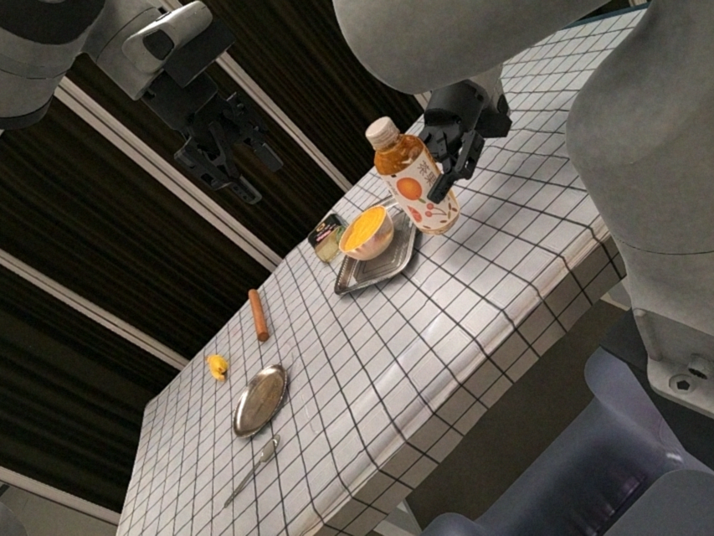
Q: delta depth the brown wooden rolling pin at x=263, y=332 vs the silver plate at x=244, y=418?
[a] 4.5 centimetres
[b] 7.6 centimetres
[c] 22.3 centimetres
[d] 13.1 centimetres
A: [d]
Q: In this picture, how far from the camera is the point at x=137, y=466?
[a] 321.2 centimetres
[b] 90.5 centimetres
[c] 48.0 centimetres
[d] 170.5 centimetres
A: [b]
Q: How far does the fruit drink bottle at x=408, y=170 lie from the point of view of this shot?
[a] 23.8 centimetres
[b] 51.7 centimetres
A: [b]
Q: 30 centimetres — is the point at x=289, y=507 closer than that to the camera?
[a] No
[b] Yes
A: [a]
